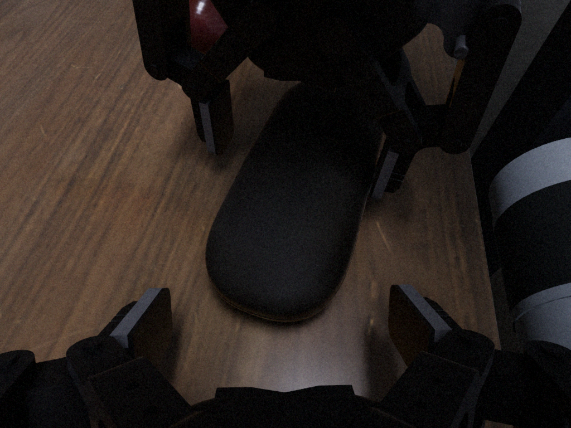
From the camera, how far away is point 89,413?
8.1cm

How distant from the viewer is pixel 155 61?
0.168m

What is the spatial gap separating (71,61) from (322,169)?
239 mm

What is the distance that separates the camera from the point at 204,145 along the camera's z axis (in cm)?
24.6

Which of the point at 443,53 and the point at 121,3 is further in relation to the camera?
the point at 121,3

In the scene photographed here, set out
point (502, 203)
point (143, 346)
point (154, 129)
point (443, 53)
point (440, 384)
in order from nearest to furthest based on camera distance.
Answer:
point (440, 384)
point (143, 346)
point (154, 129)
point (443, 53)
point (502, 203)

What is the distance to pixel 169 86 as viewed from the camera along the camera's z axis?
0.919 feet

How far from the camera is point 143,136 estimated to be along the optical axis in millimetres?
249

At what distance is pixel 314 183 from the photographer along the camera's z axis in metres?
0.183

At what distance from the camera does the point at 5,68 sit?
28.8 centimetres

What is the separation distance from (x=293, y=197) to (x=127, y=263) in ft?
0.313

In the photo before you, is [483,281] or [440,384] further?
[483,281]

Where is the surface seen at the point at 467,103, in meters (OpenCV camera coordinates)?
(0.067, -0.040, 0.136)

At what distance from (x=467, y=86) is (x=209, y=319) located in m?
0.148

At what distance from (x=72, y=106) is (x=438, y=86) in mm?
273

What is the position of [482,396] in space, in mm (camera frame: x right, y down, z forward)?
(51, 48, 96)

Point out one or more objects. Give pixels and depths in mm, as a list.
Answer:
- glasses case [310,157]: 192 mm

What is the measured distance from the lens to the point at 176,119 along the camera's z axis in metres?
0.260
